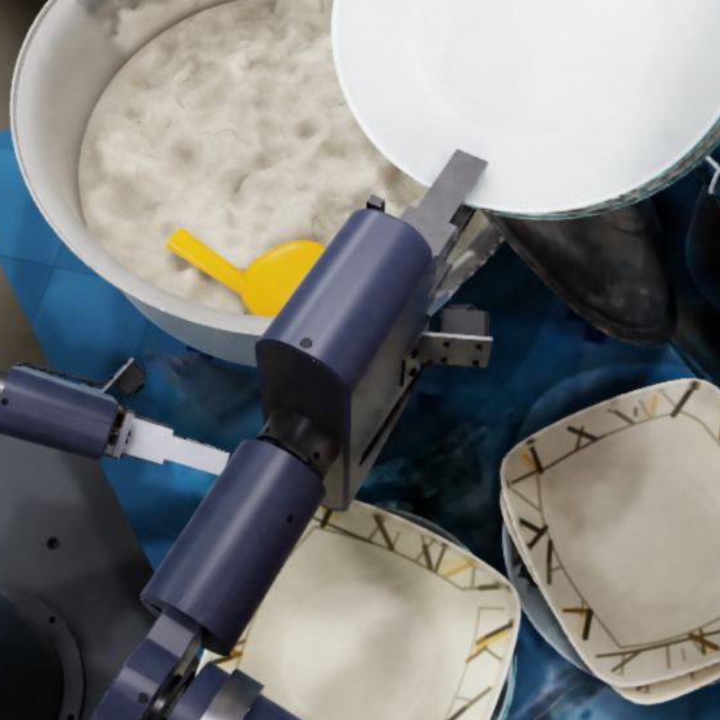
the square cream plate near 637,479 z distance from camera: 38.3 inches
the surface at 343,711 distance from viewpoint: 35.6 inches
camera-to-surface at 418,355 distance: 22.0 inches
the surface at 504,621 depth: 36.0 inches
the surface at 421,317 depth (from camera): 22.0 inches
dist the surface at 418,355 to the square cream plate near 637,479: 18.5 inches
